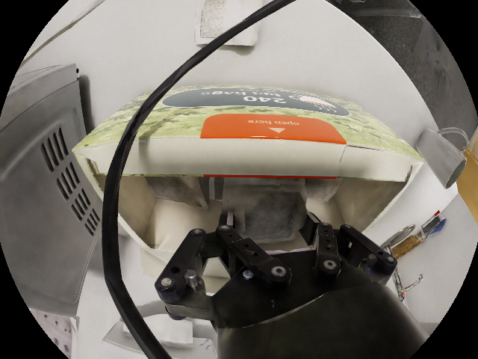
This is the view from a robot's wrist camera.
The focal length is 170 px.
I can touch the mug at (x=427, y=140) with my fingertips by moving 30 cm to the right, 10 cm up and 1 cm forward.
